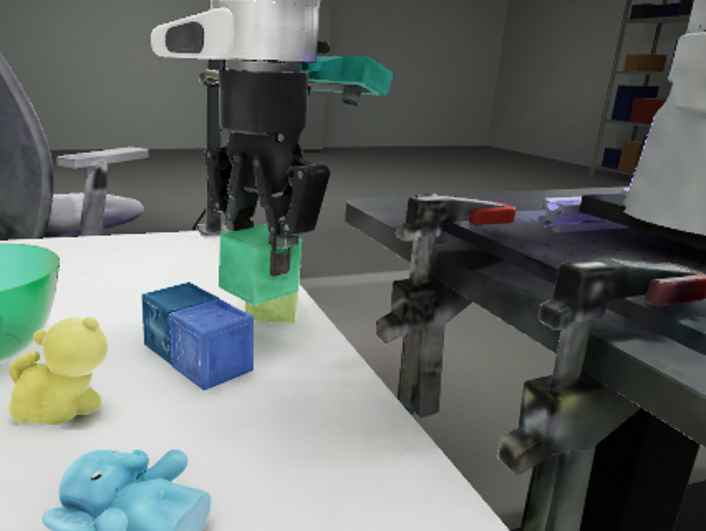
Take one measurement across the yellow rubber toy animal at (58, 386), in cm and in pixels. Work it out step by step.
Physical span ~ 7.9 cm
Endpoints: (58, 321), (58, 424)
Apparent span = 424 - 321 = 103 px
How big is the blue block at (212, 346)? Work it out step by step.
Physical span ~ 8.0 cm
Endpoints: (210, 300), (214, 386)
Apparent span = sqrt((214 - 210)**2 + (386 - 300)**2) = 86 px
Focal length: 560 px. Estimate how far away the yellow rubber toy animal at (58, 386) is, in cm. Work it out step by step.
Depth = focal length * physical span / apparent span = 560 * 7.9 / 103 = 43.0 cm
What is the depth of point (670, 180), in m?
0.427
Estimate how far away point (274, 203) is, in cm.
47.1
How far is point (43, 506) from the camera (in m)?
0.344
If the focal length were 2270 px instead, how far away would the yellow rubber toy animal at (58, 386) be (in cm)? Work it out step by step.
Depth = focal length * physical span / apparent span = 2270 * 7.9 / 103 = 174.1 cm
